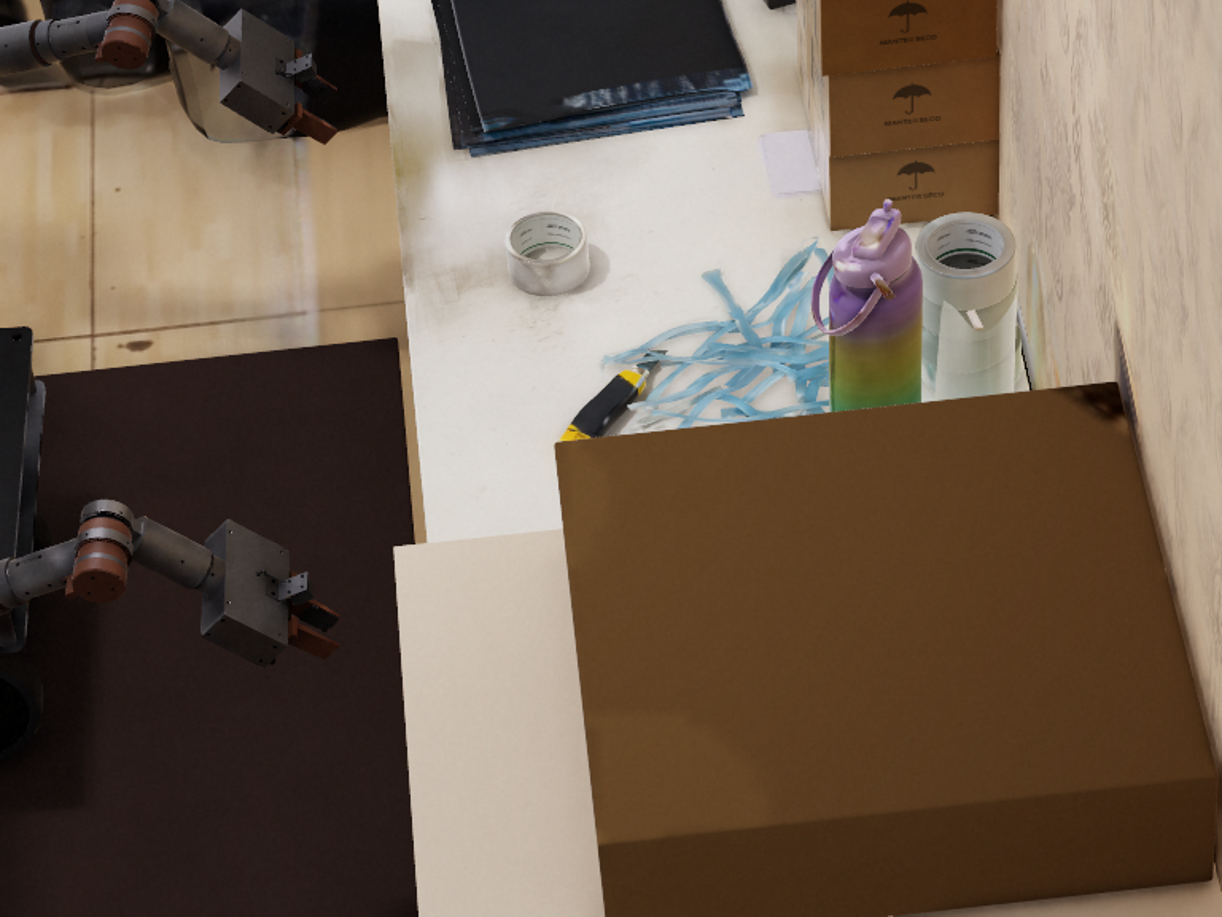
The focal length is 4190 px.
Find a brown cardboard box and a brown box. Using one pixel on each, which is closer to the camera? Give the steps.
Brown cardboard box: pixel (960, 712), depth ≈ 356.2 cm
Brown box: pixel (950, 120), depth ≈ 455.8 cm
Comparison: 356.2 < 455.8
Answer: brown cardboard box
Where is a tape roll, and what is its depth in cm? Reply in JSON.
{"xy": [996, 284], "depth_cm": 433.5}
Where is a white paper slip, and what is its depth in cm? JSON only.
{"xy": [793, 164], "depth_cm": 475.2}
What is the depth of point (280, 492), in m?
5.44
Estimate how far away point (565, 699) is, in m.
3.79
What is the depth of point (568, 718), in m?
3.77
